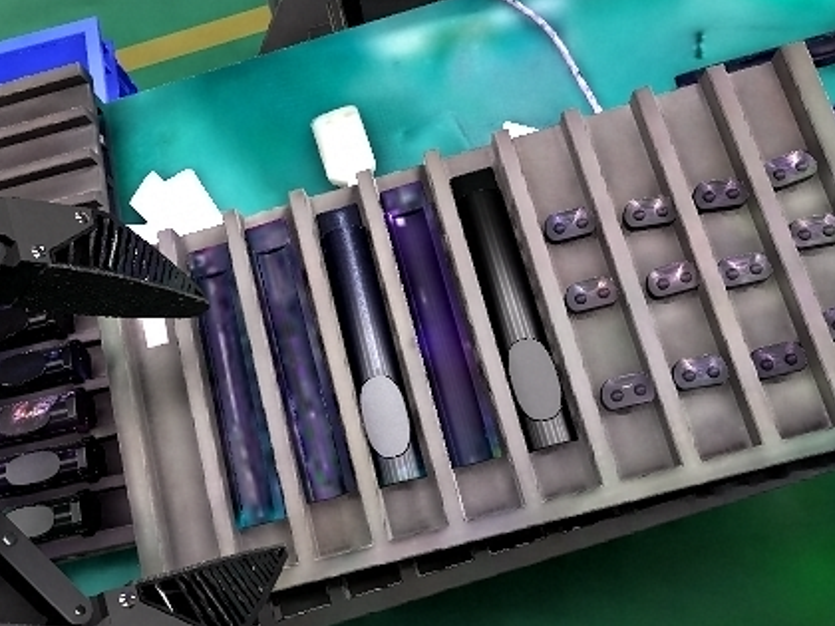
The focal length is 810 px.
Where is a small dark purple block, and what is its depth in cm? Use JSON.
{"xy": [778, 358], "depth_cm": 33.3}
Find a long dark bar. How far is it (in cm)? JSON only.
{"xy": [446, 354], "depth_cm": 35.5}
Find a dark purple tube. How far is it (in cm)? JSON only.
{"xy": [325, 471], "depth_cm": 35.2}
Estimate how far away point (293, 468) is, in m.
0.348
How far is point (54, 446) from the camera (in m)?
0.509
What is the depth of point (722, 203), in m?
0.349
